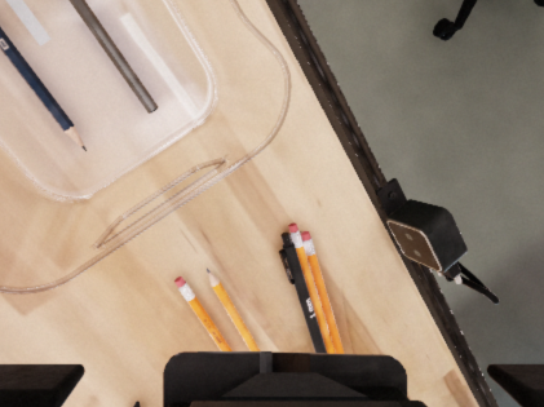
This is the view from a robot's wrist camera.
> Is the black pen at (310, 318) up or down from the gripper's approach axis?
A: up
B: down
B
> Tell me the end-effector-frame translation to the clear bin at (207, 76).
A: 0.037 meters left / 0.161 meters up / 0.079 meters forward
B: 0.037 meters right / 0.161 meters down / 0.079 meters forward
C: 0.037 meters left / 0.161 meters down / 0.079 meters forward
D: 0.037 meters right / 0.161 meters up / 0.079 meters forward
A
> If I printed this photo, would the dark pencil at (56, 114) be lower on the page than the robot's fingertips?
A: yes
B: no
B
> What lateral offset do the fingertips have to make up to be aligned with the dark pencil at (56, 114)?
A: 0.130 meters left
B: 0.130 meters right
A
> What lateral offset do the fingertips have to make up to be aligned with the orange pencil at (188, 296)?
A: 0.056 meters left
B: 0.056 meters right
A
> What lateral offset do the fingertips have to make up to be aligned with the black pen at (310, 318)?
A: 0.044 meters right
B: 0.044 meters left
A
